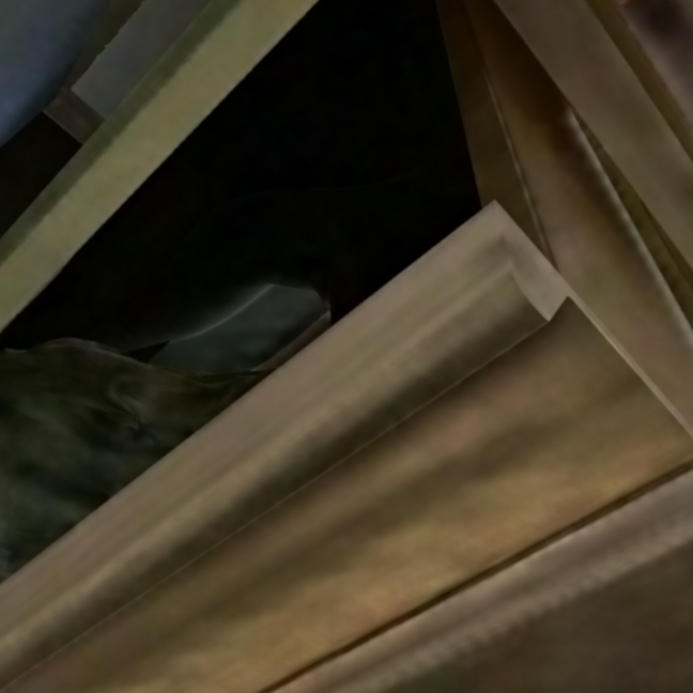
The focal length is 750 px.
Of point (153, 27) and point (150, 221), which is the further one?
point (153, 27)

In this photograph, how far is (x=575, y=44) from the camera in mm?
212

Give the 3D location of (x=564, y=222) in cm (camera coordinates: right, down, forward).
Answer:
(5.0, -2.8, 17.0)

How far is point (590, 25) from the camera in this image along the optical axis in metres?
0.209

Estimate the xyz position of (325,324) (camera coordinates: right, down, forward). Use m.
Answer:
(-0.015, -0.015, 0.555)

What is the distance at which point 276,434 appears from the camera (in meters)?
0.081

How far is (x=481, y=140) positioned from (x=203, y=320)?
0.997 ft

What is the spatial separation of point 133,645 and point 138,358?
40.4 cm

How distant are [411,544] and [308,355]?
0.036m

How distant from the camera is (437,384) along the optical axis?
0.232 feet

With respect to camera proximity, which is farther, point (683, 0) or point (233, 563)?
point (683, 0)

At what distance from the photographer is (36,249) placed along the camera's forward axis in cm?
26.0

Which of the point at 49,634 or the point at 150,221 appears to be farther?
the point at 150,221

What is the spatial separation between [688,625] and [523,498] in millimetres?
27

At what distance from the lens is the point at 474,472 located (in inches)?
3.83

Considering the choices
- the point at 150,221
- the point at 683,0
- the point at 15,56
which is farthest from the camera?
the point at 15,56

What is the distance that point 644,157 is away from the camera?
22.9 cm

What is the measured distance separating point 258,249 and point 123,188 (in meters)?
0.185

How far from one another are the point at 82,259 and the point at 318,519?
492 mm

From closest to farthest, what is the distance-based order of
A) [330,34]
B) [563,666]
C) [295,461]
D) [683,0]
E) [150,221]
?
[295,461] < [563,666] < [683,0] < [330,34] < [150,221]

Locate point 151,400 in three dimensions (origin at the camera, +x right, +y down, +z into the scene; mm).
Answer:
(-68, 19, 269)

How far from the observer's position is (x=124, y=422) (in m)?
0.263

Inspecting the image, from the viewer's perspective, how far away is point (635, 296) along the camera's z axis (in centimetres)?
20.0
